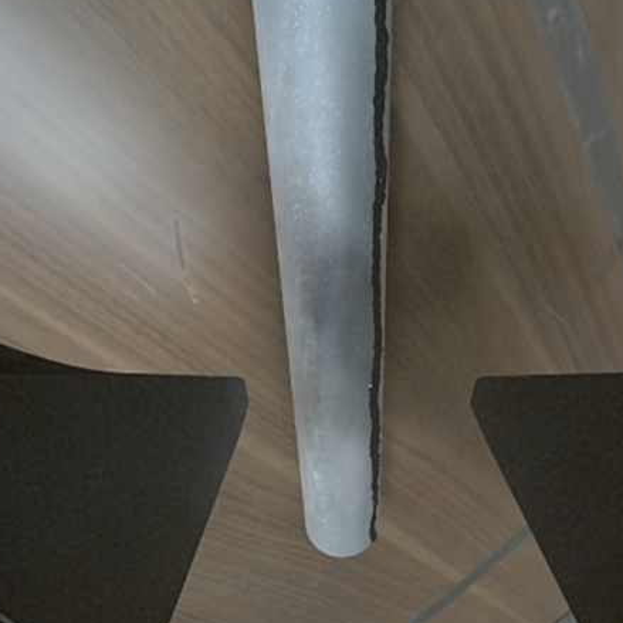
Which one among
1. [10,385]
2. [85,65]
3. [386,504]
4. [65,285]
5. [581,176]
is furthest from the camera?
[386,504]

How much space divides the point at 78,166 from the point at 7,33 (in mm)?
41

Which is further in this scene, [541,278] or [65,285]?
[541,278]

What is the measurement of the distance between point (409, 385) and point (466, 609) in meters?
0.299

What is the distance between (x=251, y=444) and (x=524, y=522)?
0.276 metres

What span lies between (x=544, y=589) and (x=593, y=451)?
46.4 cm

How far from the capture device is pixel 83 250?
15.3cm

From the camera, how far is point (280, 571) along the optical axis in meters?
0.248

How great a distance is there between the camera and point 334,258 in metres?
0.127

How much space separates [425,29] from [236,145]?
0.093 meters

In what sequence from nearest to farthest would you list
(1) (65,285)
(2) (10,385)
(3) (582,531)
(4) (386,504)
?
(2) (10,385) → (3) (582,531) → (1) (65,285) → (4) (386,504)

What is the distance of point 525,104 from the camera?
16.5cm

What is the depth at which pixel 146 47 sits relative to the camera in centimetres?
13.4

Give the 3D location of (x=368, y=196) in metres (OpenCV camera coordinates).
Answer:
(0.022, -0.040, 0.122)

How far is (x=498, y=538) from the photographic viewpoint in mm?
295

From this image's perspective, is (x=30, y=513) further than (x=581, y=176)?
No

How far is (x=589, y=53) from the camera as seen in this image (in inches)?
6.38

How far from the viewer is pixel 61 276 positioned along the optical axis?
0.508 ft

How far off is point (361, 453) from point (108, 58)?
186mm

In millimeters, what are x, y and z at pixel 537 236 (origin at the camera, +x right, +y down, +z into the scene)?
(134, -43, 192)

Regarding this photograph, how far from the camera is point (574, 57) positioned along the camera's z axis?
161 millimetres

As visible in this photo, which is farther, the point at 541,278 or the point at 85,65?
the point at 541,278

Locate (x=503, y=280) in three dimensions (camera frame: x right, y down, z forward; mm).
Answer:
(117, -18, 198)
